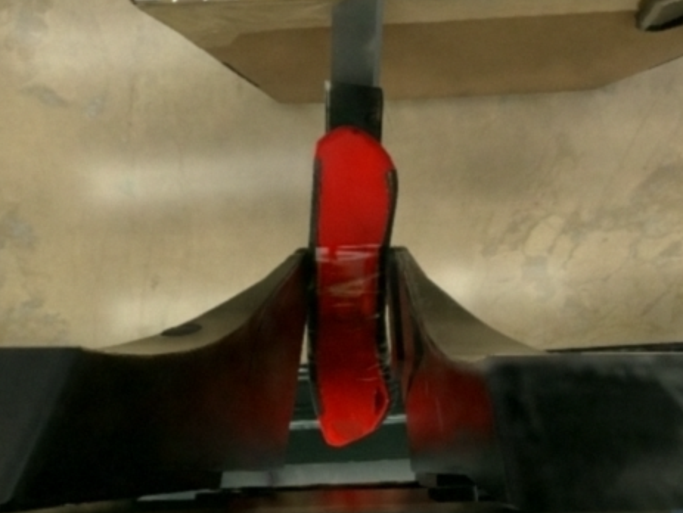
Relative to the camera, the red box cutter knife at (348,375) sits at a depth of 0.155 m.
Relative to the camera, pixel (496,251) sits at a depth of 0.311 m.
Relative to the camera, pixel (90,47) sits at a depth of 0.308 m.
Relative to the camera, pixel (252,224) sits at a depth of 0.328 m.
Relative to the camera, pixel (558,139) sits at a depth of 0.283 m.
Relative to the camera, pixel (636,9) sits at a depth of 0.126 m.
